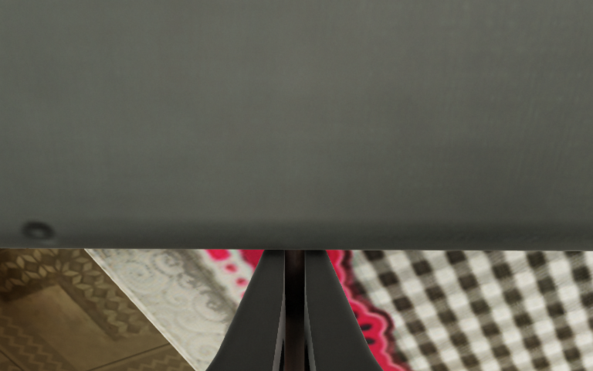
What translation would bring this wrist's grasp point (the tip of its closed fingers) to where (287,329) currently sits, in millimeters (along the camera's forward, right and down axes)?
(4, -1, 12)

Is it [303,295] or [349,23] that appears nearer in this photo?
[349,23]

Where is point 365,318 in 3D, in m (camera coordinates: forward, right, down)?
(0.185, 0.018, 0.035)

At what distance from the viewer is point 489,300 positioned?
7.13 inches

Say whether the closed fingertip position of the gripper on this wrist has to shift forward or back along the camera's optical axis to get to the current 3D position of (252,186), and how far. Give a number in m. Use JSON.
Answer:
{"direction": "back", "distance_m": 0.023}

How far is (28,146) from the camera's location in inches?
4.00

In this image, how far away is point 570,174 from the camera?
104 millimetres

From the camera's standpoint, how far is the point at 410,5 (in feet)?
0.29

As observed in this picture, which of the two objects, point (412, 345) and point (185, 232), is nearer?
point (185, 232)

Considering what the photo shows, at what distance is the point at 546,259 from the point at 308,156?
9.4 centimetres

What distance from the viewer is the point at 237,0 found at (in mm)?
89

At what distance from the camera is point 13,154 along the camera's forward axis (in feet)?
0.34

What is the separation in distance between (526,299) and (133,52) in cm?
12.8

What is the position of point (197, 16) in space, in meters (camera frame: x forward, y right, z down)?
(0.090, -0.013, -0.022)

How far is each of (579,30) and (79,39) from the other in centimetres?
6.5

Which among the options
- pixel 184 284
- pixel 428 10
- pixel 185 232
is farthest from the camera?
pixel 184 284

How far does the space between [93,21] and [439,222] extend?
5.8 cm

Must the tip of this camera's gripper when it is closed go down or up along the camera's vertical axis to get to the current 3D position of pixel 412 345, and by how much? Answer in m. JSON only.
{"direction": "down", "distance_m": 0.029}

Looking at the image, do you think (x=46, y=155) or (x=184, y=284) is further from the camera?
(x=184, y=284)

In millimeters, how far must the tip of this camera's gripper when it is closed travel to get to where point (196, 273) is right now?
52

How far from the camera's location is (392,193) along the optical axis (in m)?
0.11

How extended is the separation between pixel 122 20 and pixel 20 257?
1198 millimetres

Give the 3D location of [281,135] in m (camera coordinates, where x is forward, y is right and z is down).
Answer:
(0.100, -0.002, -0.007)

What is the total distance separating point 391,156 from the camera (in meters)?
0.10

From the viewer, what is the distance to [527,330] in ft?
0.62

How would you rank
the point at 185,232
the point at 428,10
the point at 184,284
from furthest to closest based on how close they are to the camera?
the point at 184,284
the point at 185,232
the point at 428,10
